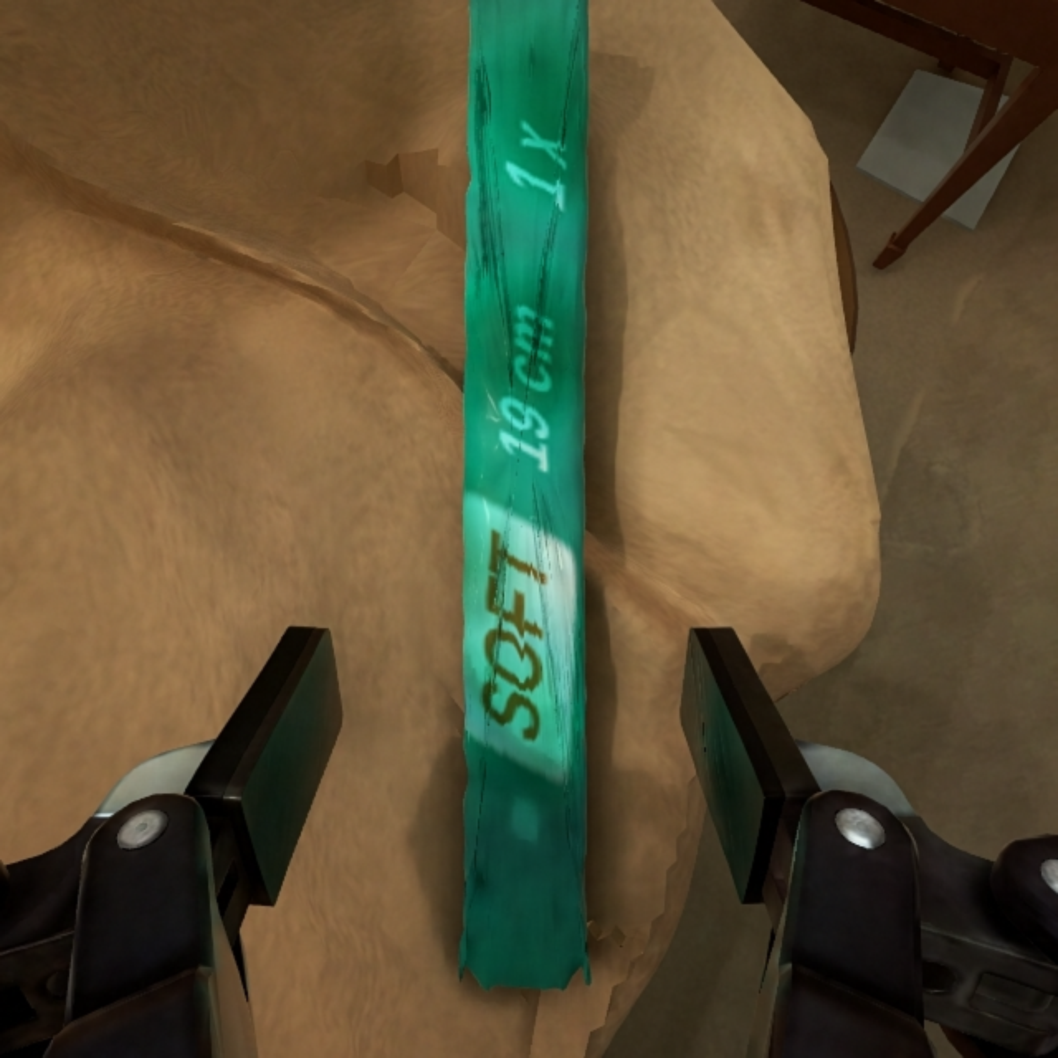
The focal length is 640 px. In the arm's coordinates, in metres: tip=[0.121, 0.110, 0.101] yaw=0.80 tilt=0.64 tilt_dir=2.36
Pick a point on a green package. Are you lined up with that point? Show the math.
Green package: at (548, 275)
Where the gripper would land, going straight down: (515, 649)
Gap right in the picture ≈ 0.008 m
Gap up in the picture ≈ 0.084 m
Picture right, in the arm's axes = (cos(yaw), sin(yaw)) = (cos(0.80), sin(0.80)) = (0.697, 0.717)
Picture up, in the arm's axes = (-sin(yaw), cos(yaw)) = (-0.717, 0.697)
Move = gap right · picture right + gap up · picture up = 0.008 · (0.697, 0.717) + 0.084 · (-0.717, 0.697) = (-0.055, 0.064) m
Goal = tip + move = (0.121, 0.110) + (-0.055, 0.064) = (0.066, 0.174) m
Distance to move = √((-0.055)² + 0.064²) = 0.084 m
Lined up (within 0.02 m)? 0.084 ≥ 0.02, so no
